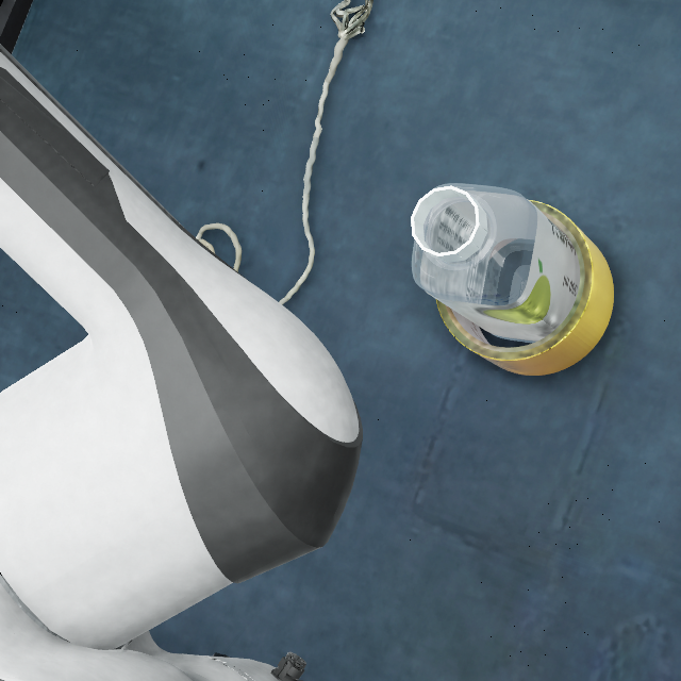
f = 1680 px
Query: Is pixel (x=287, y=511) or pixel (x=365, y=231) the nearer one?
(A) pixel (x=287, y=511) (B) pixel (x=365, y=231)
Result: A
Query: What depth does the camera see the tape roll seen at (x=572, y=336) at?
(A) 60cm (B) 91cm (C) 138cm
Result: B
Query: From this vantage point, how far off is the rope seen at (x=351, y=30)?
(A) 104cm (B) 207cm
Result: A
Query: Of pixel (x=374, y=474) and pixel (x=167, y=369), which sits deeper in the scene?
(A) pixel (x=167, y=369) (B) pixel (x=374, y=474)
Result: B
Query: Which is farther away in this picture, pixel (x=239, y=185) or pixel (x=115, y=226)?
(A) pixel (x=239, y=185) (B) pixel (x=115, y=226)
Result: A
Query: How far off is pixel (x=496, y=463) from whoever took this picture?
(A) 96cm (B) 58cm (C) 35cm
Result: A
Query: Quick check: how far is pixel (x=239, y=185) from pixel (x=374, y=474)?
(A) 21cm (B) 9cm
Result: A
